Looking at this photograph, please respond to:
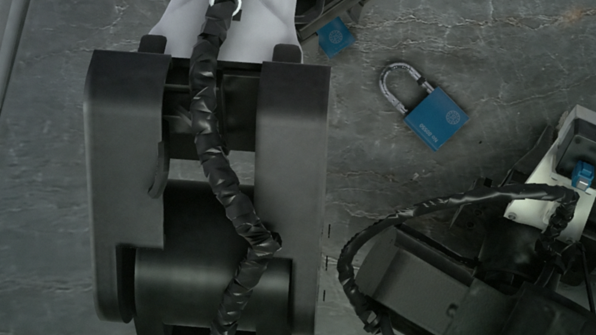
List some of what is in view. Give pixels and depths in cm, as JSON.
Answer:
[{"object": "large blue padlock", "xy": [429, 116], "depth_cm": 75.6}]

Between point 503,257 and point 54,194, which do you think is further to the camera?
point 54,194

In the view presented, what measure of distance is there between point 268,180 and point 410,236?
0.399m

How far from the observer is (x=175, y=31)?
392mm

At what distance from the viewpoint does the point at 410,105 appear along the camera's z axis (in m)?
0.773

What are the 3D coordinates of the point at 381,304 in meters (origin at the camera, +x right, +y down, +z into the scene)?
(0.052, 0.086, 0.630)

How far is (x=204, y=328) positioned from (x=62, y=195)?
359mm

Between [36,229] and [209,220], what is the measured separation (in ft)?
1.329

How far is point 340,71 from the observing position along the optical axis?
778 mm

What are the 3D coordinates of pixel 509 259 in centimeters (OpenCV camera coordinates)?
(14.0, 6.1, 66.6)

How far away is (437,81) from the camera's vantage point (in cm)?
77.4

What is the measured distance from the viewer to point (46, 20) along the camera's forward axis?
791mm

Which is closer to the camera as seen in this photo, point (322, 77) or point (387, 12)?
point (322, 77)

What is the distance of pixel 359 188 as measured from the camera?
76.9 cm

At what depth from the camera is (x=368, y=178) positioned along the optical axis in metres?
0.769

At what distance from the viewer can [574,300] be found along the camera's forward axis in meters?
0.755

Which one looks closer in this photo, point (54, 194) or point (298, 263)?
point (298, 263)

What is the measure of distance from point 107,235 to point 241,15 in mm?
101
